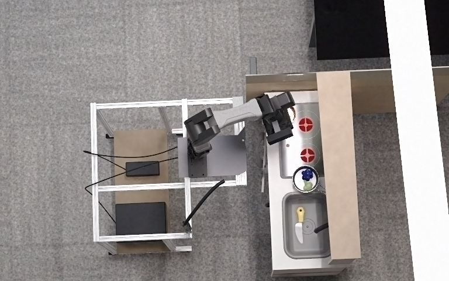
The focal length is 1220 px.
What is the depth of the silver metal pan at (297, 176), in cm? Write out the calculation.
Physical size ≈ 9.4 cm
Edge pixels: (308, 192), (311, 166)
Size in pixels = √((311 − 308)² + (192 − 166)²) = 26 px
Distance = focal length × physical size / size in pixels = 1220 × 9.4 / 26 = 441.1 cm
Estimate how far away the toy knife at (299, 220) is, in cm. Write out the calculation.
Physical size ≈ 12.0 cm
Edge pixels: (298, 239), (300, 207)
Size in pixels = √((300 − 298)² + (239 − 207)²) = 32 px
Distance = focal length × physical size / size in pixels = 1220 × 12.0 / 32 = 457.5 cm
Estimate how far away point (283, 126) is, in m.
4.301
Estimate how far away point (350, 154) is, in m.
4.041
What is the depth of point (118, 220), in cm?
494.6
